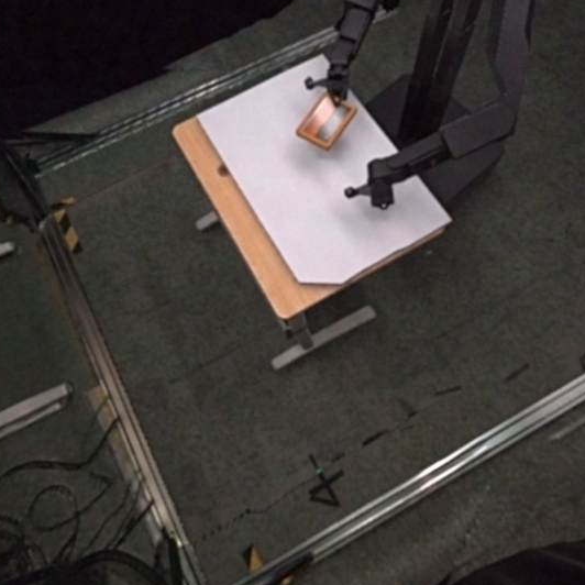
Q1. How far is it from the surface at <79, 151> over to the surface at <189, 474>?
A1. approximately 1.70 m

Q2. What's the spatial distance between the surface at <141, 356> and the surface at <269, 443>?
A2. approximately 0.69 m

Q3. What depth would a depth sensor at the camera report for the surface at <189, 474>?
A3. approximately 2.00 m

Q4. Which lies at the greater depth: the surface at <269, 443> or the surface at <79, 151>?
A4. the surface at <79, 151>

